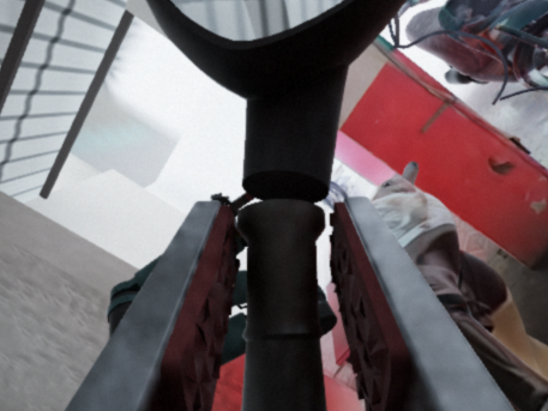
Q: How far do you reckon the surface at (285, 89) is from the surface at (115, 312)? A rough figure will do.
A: 53 cm
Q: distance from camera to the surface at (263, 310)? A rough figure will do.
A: 6 cm
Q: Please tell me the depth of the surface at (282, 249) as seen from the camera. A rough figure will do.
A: 7 cm
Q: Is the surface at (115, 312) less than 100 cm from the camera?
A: yes
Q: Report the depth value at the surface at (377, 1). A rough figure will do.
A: 7 cm
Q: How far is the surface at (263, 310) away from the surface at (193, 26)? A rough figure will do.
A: 6 cm
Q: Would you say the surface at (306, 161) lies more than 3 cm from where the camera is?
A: yes
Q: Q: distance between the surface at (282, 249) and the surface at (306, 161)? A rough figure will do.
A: 2 cm
